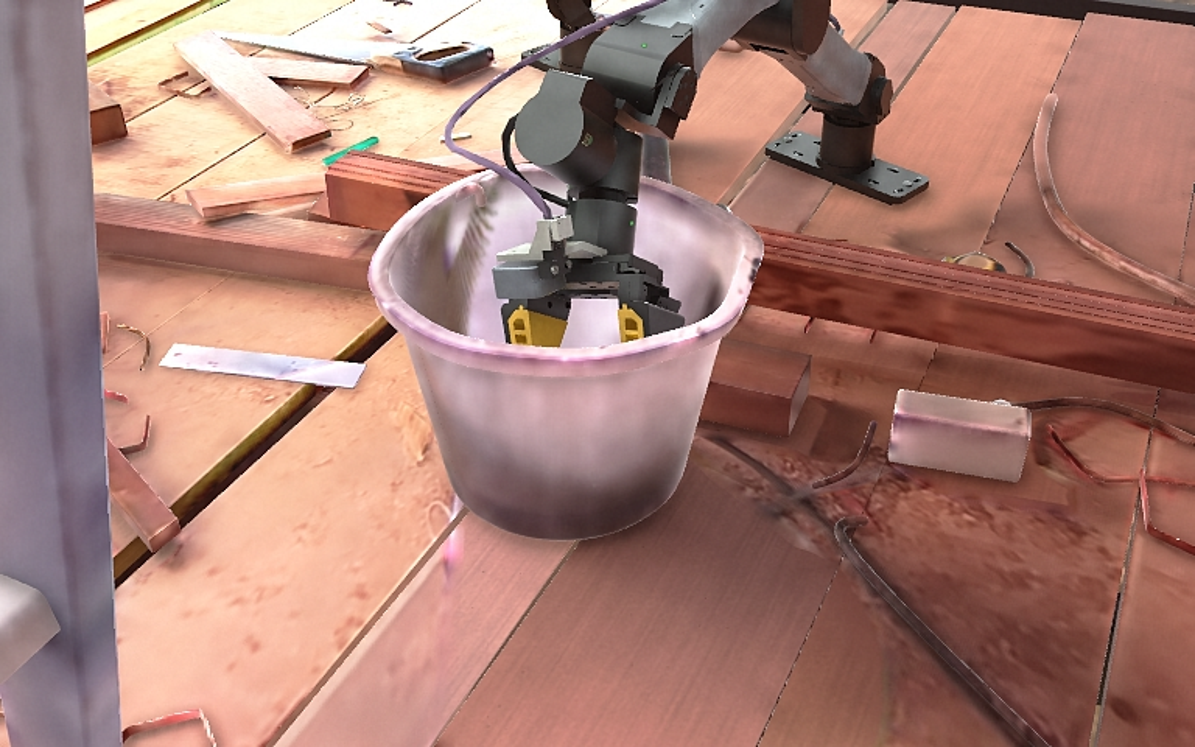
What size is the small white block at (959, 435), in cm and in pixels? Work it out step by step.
Real size ≈ 10.7 cm
Edge pixels: (891, 424), (1028, 446)
Size in the image = √((1028 − 891)² + (446 − 424)²) = 139 px
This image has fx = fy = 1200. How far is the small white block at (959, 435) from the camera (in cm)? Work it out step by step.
Depth = focal length × real size / size in the image = 1200 × 10.7 / 139 = 92.4 cm
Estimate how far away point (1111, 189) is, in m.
1.408
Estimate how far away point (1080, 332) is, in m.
1.033
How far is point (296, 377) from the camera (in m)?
1.119
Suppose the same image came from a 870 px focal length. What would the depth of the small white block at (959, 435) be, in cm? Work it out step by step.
Depth = focal length × real size / size in the image = 870 × 10.7 / 139 = 67.0 cm
